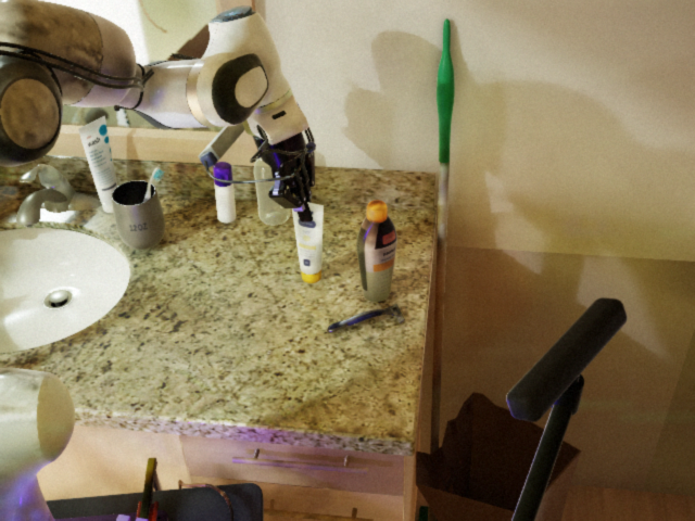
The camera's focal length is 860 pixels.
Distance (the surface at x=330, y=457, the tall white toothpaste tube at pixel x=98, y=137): 0.73 m.
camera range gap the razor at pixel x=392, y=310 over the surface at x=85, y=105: 0.41 m.
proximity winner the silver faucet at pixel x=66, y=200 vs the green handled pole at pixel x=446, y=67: The green handled pole.
